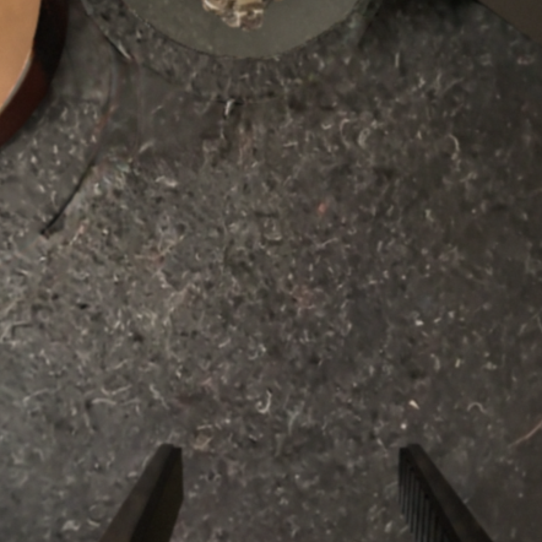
If I'm looking through this camera, how far away is the point at (41, 423)? -> About 30.8 cm.
What depth would a depth sensor at the camera report for the point at (540, 211)? -> About 28.3 cm.
the depth at the point at (497, 222)? -> About 28.4 cm.
How far would I have to move to get from the point at (497, 222) to the point at (507, 297) in a straight line? -> About 5.7 cm.
